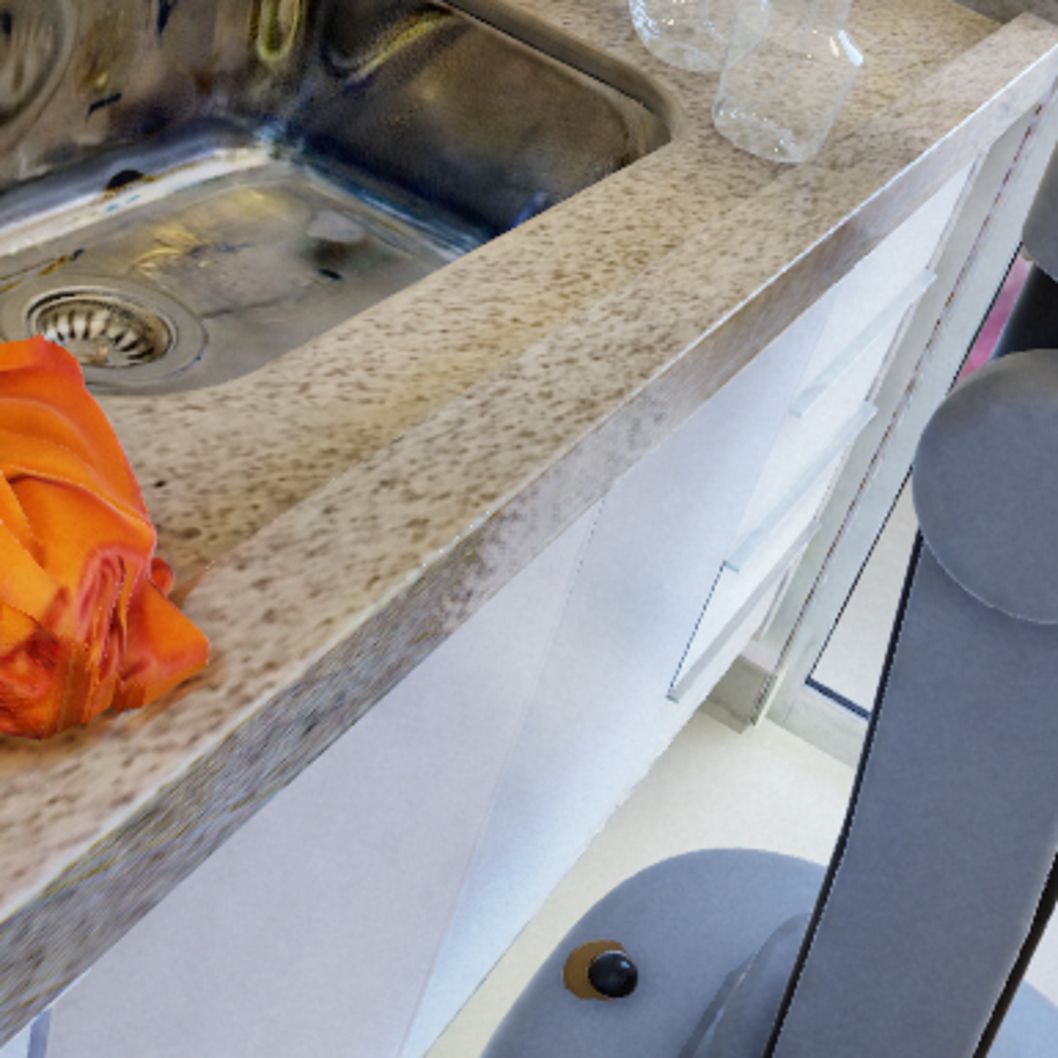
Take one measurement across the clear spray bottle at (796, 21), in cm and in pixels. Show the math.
Actual size ≈ 7.2 cm
Edges: (747, 5), (857, 41)
Size in pixels = sqrt((857 - 747)^2 + (41 - 5)^2) = 116 px
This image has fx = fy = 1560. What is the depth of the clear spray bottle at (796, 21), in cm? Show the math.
Depth = focal length * actual size / size in pixels = 1560 * 7.2 / 116 = 96.8 cm
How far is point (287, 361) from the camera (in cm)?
64.3
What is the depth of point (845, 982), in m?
1.000
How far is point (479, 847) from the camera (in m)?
1.012
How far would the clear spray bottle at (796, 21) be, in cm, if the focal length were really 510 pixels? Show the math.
Depth = focal length * actual size / size in pixels = 510 * 7.2 / 116 = 31.7 cm
